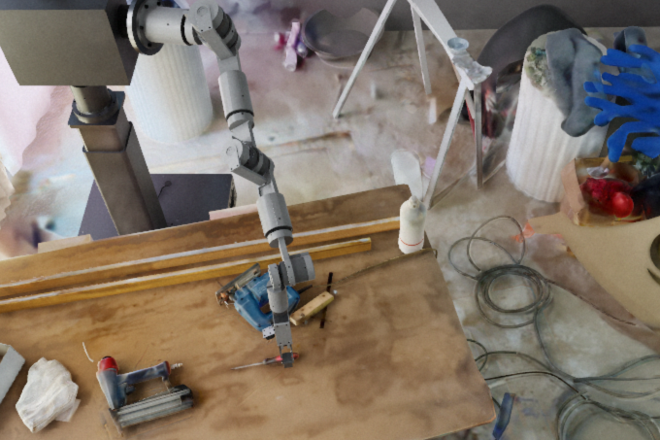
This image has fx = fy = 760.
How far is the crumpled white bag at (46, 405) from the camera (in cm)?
204.8
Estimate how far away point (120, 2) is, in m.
2.054
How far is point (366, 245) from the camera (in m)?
2.292
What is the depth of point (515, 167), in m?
3.473
